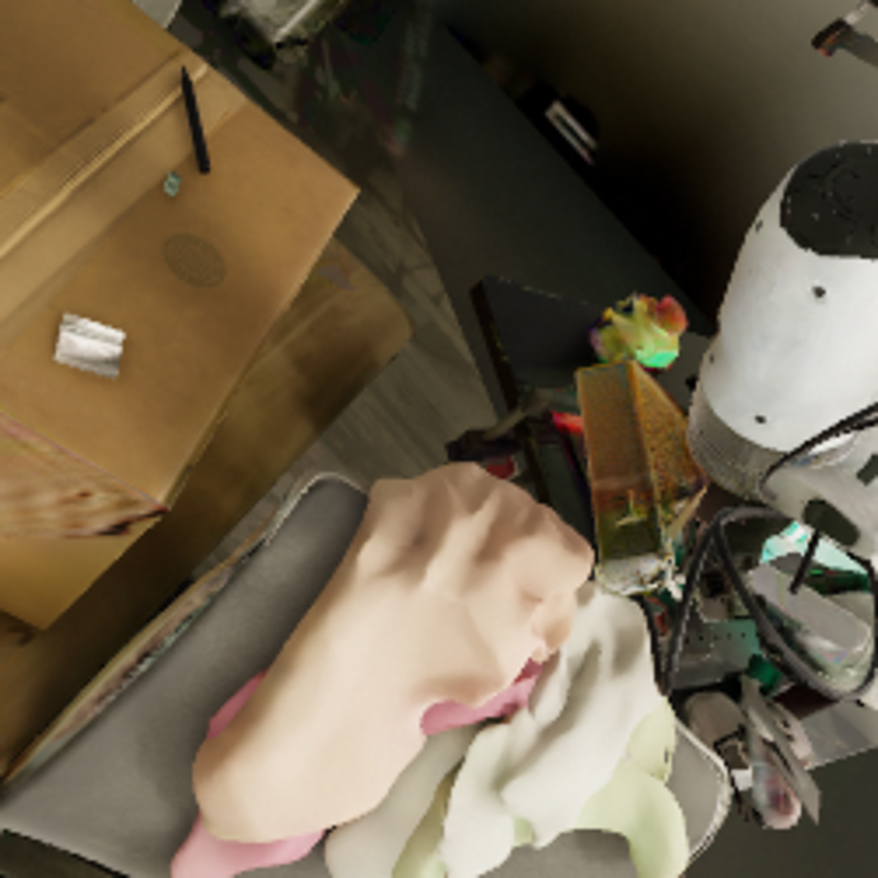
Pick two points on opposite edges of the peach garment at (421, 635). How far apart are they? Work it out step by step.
Physical size: about 28.6 cm
Opposite edges: (289, 835), (518, 490)
Size in the image = sqrt((518 - 289)^2 + (835 - 490)^2) = 414 px
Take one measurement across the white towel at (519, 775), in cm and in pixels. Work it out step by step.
Physical size: about 10.0 cm
Opposite edges: (469, 724), (571, 828)
Size in the image = sqrt((571 - 469)^2 + (828 - 724)^2) = 146 px
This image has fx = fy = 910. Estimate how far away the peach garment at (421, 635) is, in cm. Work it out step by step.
Distance = focal length * physical size / size in the image = 910 * 28.6 / 414 = 62.9 cm
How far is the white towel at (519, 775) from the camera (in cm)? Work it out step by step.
Distance = focal length * physical size / size in the image = 910 * 10.0 / 146 = 62.3 cm
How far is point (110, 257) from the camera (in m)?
0.691
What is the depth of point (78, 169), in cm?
71.1
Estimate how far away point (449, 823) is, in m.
0.621
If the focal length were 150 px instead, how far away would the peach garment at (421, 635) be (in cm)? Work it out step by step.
Distance = focal length * physical size / size in the image = 150 * 28.6 / 414 = 10.4 cm
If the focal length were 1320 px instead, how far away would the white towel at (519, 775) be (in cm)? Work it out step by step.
Distance = focal length * physical size / size in the image = 1320 * 10.0 / 146 = 90.4 cm
